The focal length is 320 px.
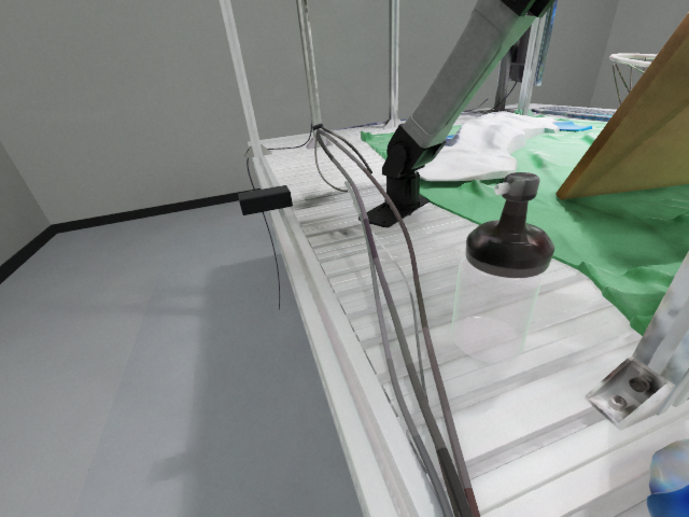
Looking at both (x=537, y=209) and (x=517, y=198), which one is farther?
(x=537, y=209)

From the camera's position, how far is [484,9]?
1.219 feet

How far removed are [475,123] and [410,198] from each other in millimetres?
503

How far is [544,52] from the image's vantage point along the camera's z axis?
115.7 cm

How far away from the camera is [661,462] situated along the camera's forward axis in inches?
7.45

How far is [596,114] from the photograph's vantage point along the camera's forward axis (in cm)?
119.0

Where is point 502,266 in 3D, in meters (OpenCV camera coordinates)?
(0.116, 0.006, 0.235)

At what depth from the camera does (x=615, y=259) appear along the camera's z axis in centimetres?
39.9

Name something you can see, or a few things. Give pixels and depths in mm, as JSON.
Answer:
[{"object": "white cloth", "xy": [470, 159], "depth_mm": 752}, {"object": "dark cable", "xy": [440, 448], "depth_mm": 218}]

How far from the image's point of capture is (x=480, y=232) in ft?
0.825

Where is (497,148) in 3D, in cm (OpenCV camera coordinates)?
(39.7, -28.6, 82.4)

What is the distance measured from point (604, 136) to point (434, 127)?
0.821 feet

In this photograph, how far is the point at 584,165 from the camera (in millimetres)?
513

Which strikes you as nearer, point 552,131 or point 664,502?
point 664,502

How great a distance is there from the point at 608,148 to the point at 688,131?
4.63 inches

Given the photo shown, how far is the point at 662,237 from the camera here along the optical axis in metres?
0.433

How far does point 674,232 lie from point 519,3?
14.69 inches
